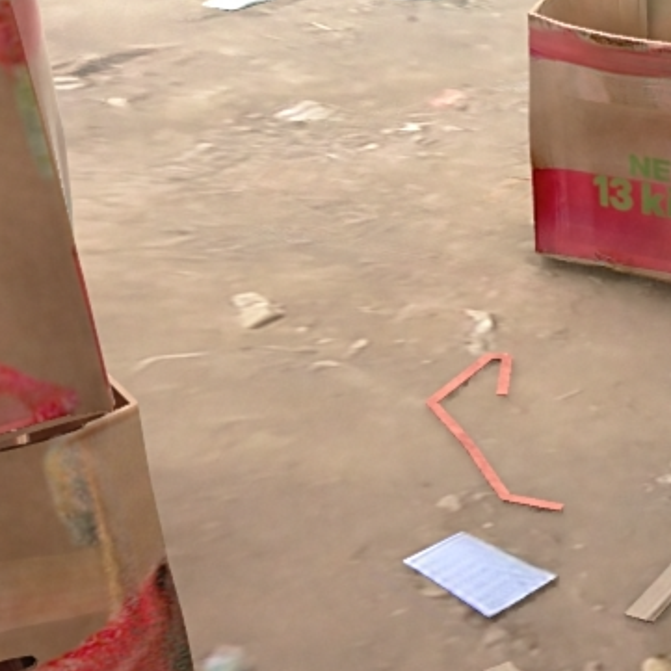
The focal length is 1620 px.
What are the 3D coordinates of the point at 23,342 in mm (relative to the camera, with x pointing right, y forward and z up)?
(-184, 960, -5)

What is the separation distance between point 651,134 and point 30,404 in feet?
2.613

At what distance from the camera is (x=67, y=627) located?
1.061 meters

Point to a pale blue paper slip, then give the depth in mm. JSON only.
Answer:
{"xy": [458, 569], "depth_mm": 1256}

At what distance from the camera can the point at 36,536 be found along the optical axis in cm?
101.6

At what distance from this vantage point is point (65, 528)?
1.016 m

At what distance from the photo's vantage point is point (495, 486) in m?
1.352

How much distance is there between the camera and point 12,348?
96.0 centimetres

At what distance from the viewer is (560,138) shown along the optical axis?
1.631 meters

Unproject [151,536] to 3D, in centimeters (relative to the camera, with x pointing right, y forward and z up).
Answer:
(-12.1, 106.3, -13.2)

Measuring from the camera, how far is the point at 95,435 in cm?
100.7

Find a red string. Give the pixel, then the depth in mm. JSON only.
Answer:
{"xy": [465, 439], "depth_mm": 1420}

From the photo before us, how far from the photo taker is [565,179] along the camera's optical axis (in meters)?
1.653
